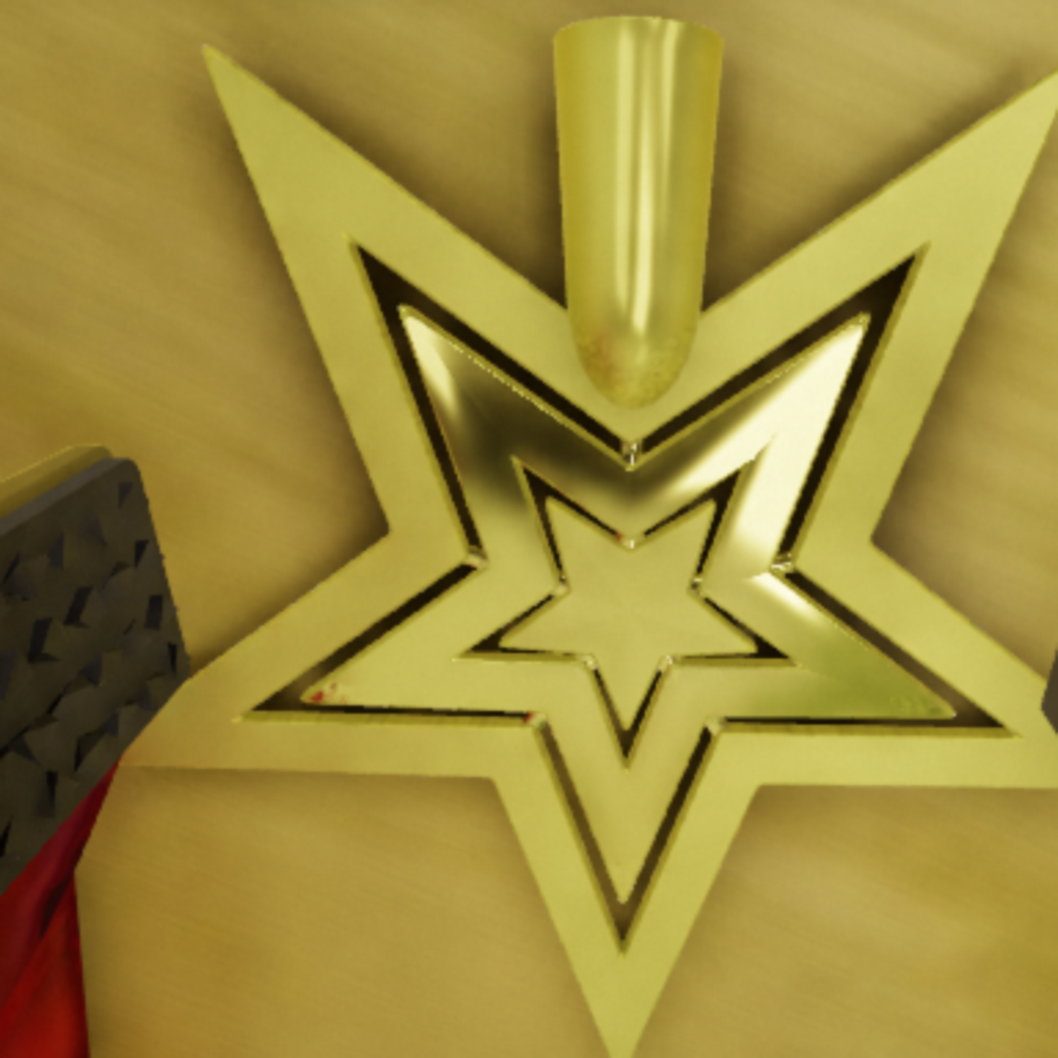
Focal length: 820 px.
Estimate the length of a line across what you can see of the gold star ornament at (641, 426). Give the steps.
Physical size ≈ 13.0 cm
Edge pixels: (584, 997), (682, 19)
Apparent size = sqrt((682 - 584)^2 + (997 - 19)^2) = 983 px
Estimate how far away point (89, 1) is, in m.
0.098
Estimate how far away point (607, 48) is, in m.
0.081
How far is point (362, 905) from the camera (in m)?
0.128
